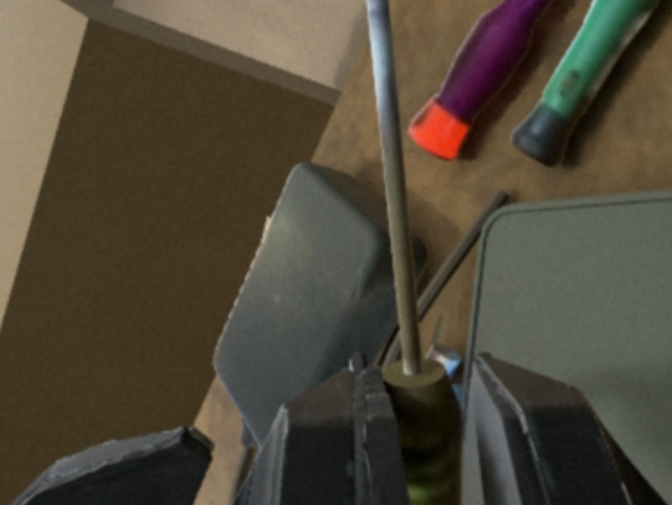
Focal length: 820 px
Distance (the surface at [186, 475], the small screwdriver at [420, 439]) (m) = 0.059
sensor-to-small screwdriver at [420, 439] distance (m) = 0.097
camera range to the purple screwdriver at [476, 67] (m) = 0.271
